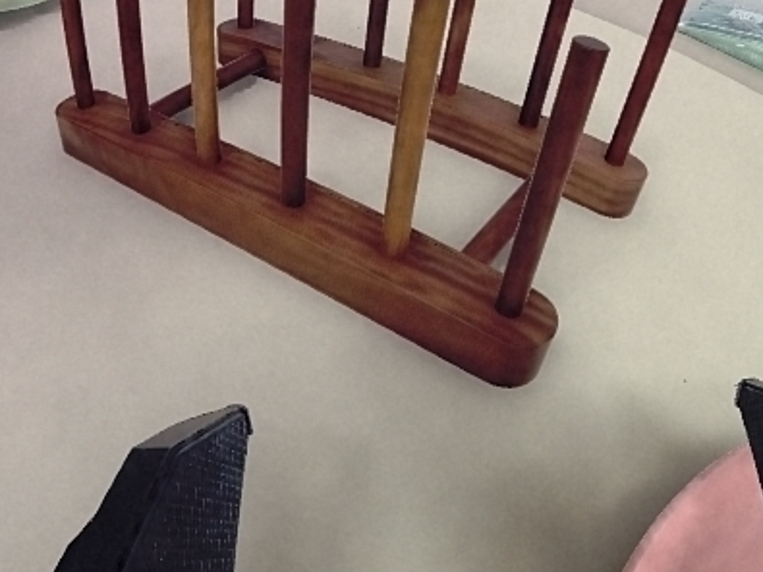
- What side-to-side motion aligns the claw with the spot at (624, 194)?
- Right by 5.8 cm.
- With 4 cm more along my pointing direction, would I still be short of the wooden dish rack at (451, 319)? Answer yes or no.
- Yes.
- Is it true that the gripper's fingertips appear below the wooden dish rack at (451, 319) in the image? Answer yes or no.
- Yes.
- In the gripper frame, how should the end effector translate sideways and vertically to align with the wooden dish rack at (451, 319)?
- Left by 0.9 cm, down by 1.1 cm.
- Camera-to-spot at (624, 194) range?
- 23.4 cm.
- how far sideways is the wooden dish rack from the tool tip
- Left by 0.9 cm.
